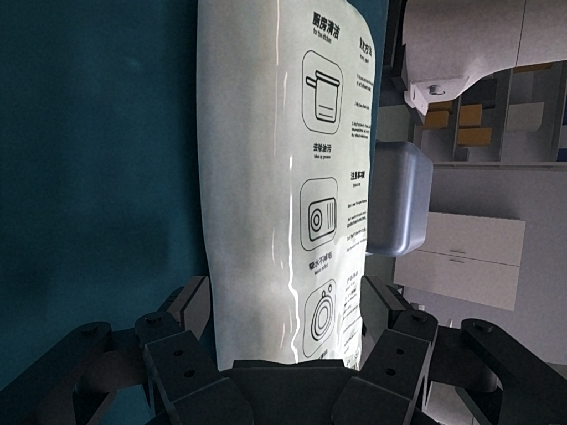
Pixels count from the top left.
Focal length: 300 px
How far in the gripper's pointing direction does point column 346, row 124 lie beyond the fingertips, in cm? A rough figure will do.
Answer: 4 centimeters
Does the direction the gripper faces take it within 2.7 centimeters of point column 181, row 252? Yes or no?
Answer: no
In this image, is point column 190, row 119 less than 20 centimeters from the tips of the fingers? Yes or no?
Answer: yes
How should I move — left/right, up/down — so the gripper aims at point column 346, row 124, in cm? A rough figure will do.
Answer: right 4 centimeters; up 9 centimeters
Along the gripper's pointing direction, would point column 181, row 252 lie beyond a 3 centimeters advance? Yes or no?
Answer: no
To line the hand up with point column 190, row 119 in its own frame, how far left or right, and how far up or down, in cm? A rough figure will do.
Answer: left 5 centimeters; up 9 centimeters
